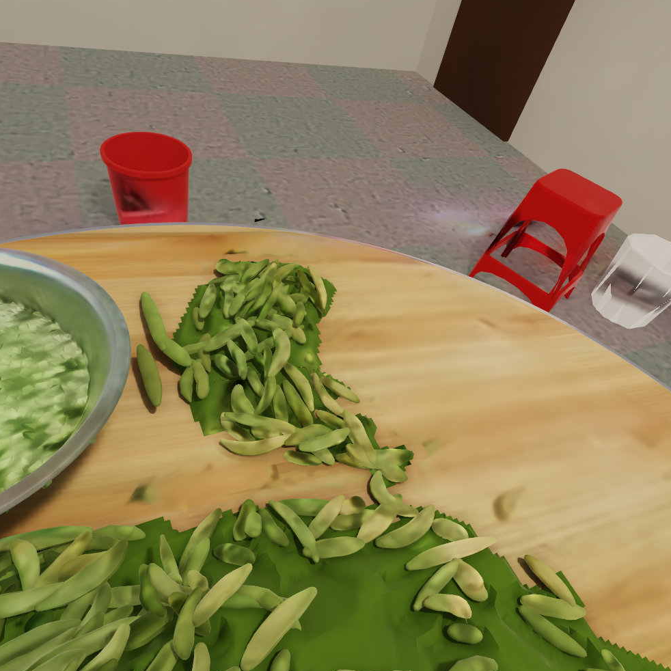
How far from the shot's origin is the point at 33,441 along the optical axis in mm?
320

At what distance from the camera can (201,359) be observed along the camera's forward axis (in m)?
0.426

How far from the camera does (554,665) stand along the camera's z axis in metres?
0.303

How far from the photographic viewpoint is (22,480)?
26.6cm

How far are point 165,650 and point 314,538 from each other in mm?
154

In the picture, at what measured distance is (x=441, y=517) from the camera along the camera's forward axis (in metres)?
0.385

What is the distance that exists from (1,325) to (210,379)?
168mm

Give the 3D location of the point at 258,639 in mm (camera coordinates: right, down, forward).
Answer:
(-35, 139, 211)

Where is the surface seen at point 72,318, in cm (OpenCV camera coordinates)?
(-22.0, -1.4, 38.6)

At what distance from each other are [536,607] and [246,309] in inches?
14.06

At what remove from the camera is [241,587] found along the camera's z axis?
0.796ft

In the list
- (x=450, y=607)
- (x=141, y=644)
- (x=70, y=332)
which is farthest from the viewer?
(x=70, y=332)

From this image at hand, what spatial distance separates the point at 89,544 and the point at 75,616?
5.8 cm

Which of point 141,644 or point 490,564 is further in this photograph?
point 490,564

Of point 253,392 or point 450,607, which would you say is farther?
point 253,392

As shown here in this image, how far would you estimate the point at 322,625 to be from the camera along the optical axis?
244 mm

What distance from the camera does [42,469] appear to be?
0.272 m
